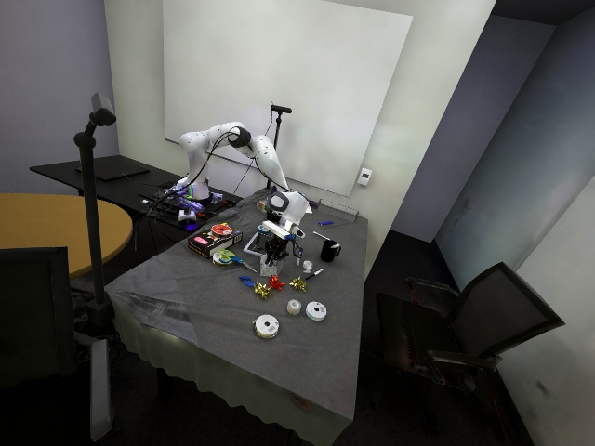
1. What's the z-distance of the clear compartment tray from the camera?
1958 mm
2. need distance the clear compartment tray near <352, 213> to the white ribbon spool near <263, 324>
1332 mm
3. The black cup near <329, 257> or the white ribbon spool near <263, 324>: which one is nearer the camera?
the white ribbon spool
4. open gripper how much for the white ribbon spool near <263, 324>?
79 mm
